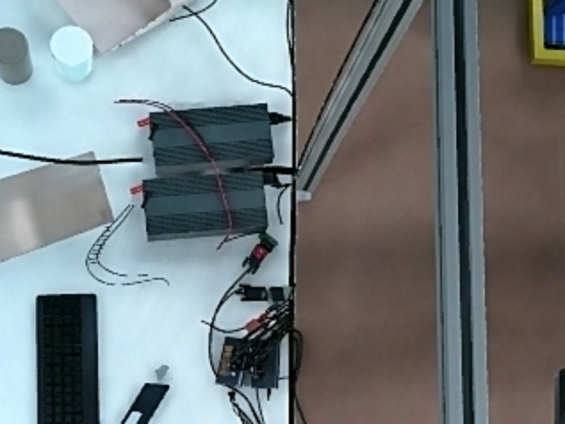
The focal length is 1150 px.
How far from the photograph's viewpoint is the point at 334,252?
238.0 cm

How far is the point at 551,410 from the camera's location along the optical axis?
2350mm

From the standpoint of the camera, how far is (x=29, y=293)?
229.5 centimetres

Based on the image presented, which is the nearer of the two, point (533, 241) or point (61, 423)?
point (61, 423)

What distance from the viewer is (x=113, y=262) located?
232.7 cm

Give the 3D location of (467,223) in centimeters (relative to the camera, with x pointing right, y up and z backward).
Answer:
(18.5, -1.1, -114.2)

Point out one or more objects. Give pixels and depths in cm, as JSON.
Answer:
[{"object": "power supply", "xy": [191, 202], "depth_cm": 231.8}, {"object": "brown cylinder", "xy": [15, 57], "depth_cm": 227.1}]

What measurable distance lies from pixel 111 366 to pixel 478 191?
1.295 meters

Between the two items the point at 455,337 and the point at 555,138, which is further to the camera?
the point at 555,138

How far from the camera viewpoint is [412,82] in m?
2.490

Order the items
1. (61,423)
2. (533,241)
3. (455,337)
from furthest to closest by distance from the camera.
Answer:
(533,241) → (61,423) → (455,337)

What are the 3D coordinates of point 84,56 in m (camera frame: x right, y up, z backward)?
(-0.386, 0.304, -2.303)

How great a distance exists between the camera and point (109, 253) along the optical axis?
2331mm

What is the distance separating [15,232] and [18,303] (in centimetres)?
14.3

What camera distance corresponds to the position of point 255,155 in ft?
7.737

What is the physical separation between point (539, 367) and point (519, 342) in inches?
2.60

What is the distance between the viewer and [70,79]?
2.397m

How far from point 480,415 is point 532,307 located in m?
1.355
